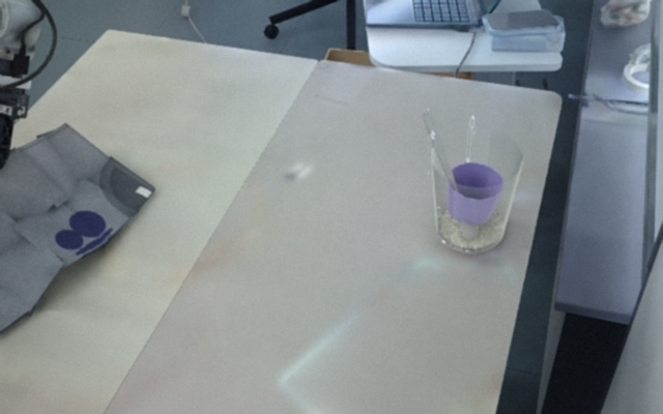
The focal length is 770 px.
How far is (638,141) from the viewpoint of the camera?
1.48 metres

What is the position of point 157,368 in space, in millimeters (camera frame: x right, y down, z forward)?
(-190, 178, 844)

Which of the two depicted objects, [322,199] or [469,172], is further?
[322,199]

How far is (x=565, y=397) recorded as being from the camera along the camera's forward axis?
1.40 meters

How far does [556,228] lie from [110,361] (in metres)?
1.43

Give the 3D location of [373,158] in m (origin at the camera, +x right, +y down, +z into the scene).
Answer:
(0.058, -0.067, 1.068)

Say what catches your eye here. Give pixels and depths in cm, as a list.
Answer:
- clear container (466, 222): 89.0 cm

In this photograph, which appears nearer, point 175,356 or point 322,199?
point 175,356

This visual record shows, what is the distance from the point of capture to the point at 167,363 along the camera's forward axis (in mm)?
848

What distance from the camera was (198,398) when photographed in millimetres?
814

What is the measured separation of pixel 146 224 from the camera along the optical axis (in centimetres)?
100.7

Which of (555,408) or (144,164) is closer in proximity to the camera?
(144,164)

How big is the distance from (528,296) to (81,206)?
1.19 m

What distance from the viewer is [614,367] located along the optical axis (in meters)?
1.28

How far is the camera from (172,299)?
91.3 centimetres

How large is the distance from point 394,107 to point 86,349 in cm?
55.8

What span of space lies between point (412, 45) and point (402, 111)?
45.1cm

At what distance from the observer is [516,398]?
1.66 m
